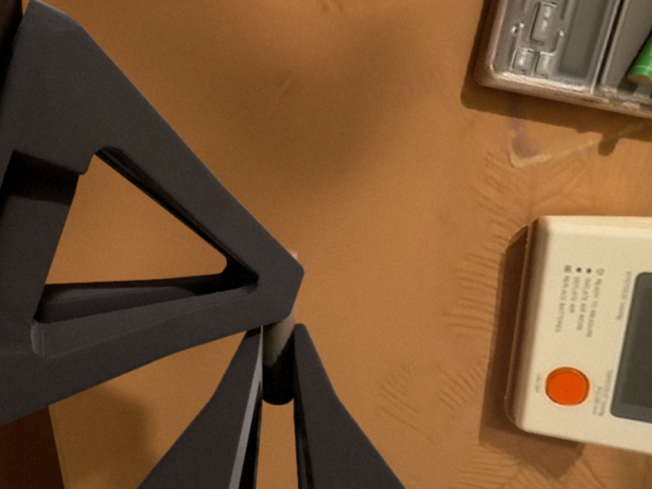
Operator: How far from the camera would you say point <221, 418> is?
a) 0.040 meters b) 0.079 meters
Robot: b)
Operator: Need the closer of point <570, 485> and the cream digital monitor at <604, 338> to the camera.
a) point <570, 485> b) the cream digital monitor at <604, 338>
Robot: b)
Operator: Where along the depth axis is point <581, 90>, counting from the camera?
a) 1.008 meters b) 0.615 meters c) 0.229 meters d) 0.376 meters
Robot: c)
